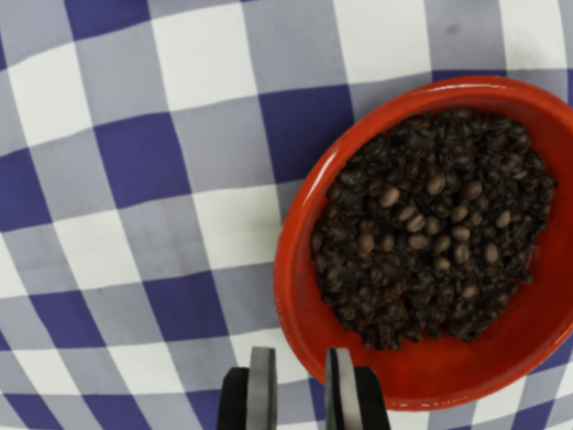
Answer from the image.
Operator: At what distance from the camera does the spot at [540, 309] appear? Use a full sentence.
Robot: The camera is separated from the spot at [540, 309] by 19.1 centimetres.
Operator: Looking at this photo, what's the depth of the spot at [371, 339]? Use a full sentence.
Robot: Looking through the camera, the spot at [371, 339] is about 20.3 centimetres away.
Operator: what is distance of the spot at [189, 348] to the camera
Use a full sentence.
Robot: Seen from the camera, the spot at [189, 348] lies at a depth of 23.7 centimetres.
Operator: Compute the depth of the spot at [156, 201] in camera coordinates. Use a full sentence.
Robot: The image puts the spot at [156, 201] at a depth of 20.1 centimetres.
